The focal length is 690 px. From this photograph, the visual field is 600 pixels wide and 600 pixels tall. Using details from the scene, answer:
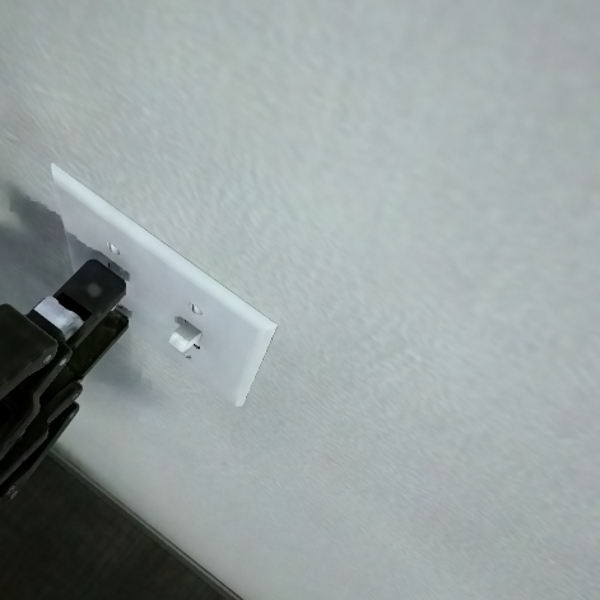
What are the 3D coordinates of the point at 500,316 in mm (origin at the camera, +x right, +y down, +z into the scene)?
(52, 4, 183)

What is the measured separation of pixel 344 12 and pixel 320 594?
644mm

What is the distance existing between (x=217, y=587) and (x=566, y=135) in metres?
1.417

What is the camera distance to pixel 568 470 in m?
0.222

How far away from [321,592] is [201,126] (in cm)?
58.1

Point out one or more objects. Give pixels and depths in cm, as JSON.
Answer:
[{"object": "light switch plate", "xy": [149, 260], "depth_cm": 28.2}]

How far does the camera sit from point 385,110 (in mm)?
151

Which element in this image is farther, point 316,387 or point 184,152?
point 316,387

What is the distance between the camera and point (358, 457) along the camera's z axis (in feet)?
1.071

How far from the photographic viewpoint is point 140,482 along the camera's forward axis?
0.875m

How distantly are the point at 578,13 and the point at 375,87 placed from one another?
0.046 meters

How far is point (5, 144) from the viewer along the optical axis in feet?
0.960

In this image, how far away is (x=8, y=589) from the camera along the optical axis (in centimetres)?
131.9

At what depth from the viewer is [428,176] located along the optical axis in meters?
0.159

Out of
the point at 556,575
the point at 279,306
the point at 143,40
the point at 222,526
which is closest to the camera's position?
the point at 143,40

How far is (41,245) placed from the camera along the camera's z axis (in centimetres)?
37.1

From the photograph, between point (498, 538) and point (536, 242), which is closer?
point (536, 242)

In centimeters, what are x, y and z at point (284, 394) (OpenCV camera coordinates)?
(-0.7, 4.4, 32.1)
